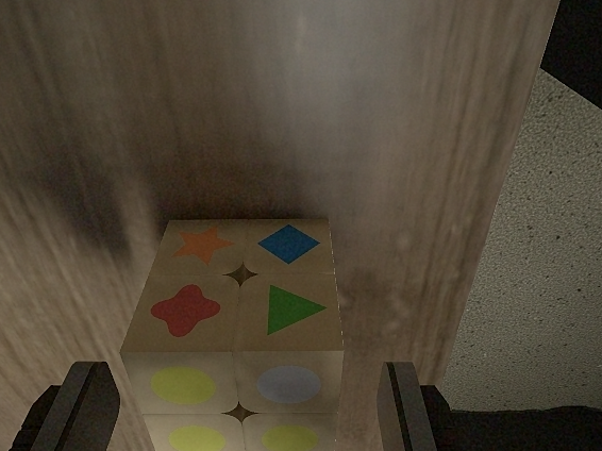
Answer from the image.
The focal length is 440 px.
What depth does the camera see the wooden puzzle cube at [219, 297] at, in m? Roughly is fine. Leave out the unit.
0.11

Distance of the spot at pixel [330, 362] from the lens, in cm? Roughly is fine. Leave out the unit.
10

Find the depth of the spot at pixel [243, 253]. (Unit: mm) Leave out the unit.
123

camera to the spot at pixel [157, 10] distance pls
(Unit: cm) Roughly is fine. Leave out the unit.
10

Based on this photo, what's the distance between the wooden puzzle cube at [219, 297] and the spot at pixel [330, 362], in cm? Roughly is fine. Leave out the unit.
3

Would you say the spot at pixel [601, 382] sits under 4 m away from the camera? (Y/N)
Y

